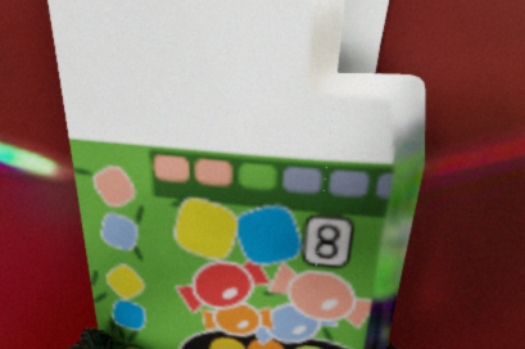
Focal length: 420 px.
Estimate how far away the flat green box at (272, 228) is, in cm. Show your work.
Real size ≈ 6.2 cm
Opposite edges: (87, 257), (415, 206)
Size in pixels = √((415 − 87)² + (257 − 206)²) = 332 px
Depth = focal length × real size ÷ size in pixels = 420 × 6.2 ÷ 332 = 7.8 cm
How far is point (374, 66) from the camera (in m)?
0.090
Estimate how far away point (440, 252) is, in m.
0.117
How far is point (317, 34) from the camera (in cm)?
6.2
